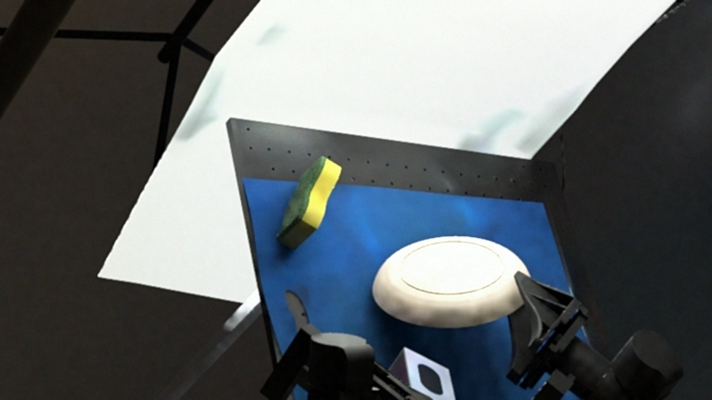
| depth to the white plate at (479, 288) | 2.13 meters. |
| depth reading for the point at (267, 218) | 2.18 meters. |
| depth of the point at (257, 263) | 2.14 meters. |
